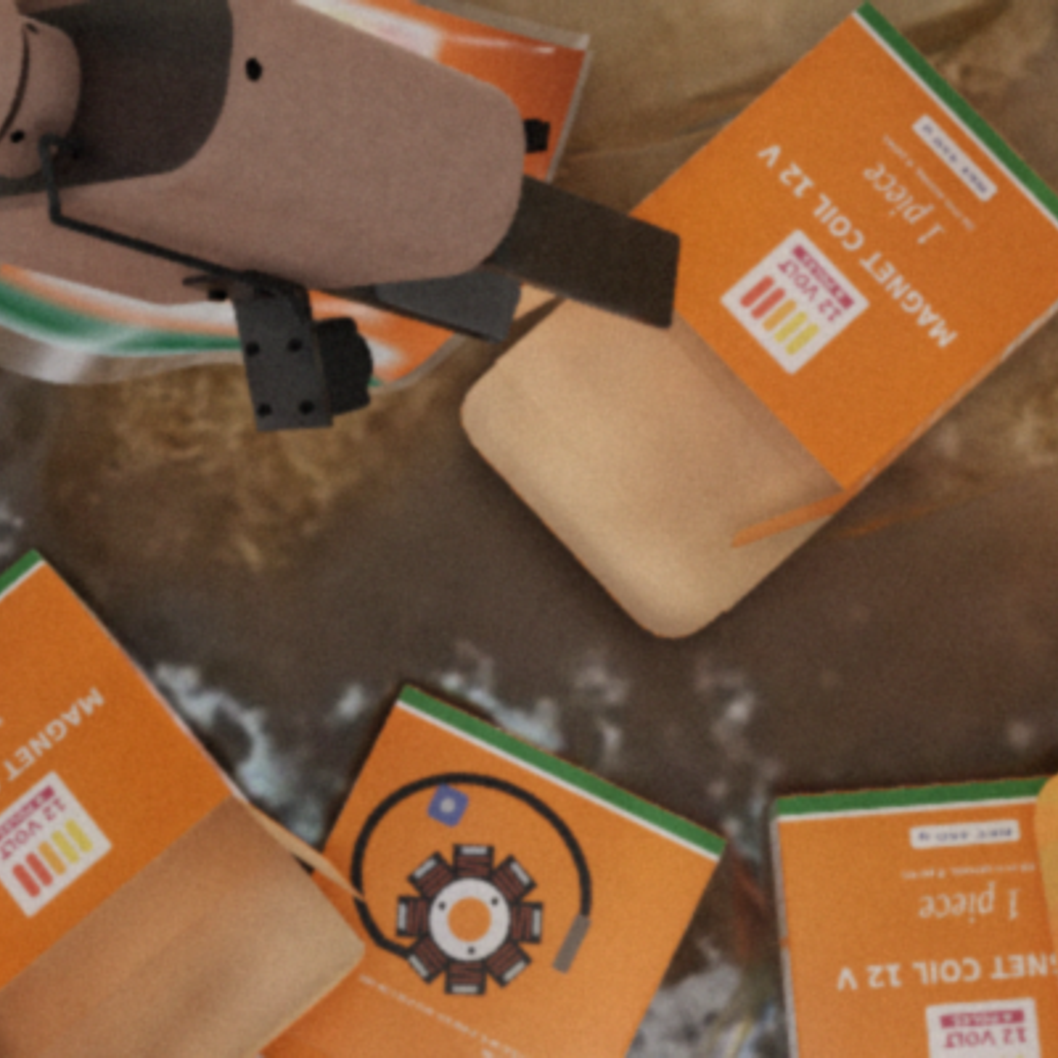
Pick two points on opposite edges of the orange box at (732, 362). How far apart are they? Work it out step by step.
True size: about 17.8 cm
Endpoints: (550, 528), (991, 127)
Apparent size = sqrt((991 - 550)^2 + (528 - 127)^2) = 596 px
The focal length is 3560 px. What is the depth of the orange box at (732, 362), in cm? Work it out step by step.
Depth = focal length * true size / apparent size = 3560 * 17.8 / 596 = 106.3 cm
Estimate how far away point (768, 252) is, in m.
1.053
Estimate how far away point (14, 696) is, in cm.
103.7
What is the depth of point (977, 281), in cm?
104.8
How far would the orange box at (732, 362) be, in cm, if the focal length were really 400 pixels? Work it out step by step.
Depth = focal length * true size / apparent size = 400 * 17.8 / 596 = 11.9 cm
